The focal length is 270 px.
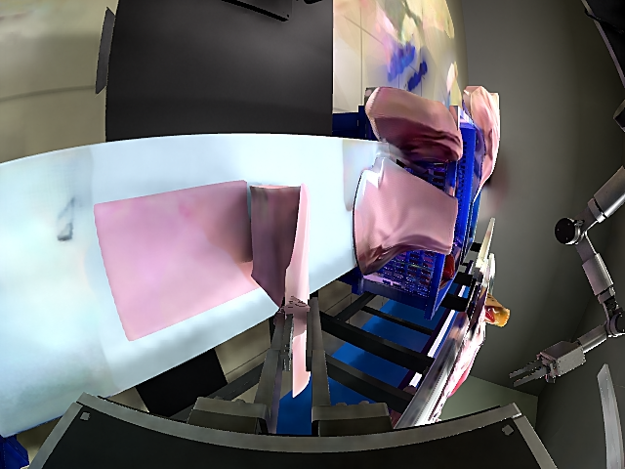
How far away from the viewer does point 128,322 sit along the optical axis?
271 mm

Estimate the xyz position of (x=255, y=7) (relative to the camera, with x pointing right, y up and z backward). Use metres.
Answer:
(-0.104, 0.412, -0.365)

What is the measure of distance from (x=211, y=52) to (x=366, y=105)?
42.7 cm

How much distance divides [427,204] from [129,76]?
723mm

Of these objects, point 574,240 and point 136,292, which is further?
point 574,240

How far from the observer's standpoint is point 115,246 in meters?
0.248

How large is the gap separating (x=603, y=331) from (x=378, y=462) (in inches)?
30.71

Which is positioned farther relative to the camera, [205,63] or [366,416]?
[205,63]

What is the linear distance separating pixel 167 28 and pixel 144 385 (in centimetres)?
86.4

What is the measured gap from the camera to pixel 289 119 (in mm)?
519

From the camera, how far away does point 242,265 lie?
0.403 m

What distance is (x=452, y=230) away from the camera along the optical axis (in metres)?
0.684

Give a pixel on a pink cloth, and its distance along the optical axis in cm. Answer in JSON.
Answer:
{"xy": [475, 103], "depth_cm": 88.1}

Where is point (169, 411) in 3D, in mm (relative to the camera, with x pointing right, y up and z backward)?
(-453, -561, -650)

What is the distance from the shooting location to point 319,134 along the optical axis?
1.969 feet

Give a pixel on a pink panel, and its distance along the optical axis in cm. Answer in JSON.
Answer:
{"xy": [287, 262], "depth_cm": 31.5}

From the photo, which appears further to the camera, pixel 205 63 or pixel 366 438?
pixel 205 63

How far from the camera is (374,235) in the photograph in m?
0.682

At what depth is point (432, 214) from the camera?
2.287ft

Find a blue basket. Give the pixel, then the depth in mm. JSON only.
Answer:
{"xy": [377, 281], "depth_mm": 959}
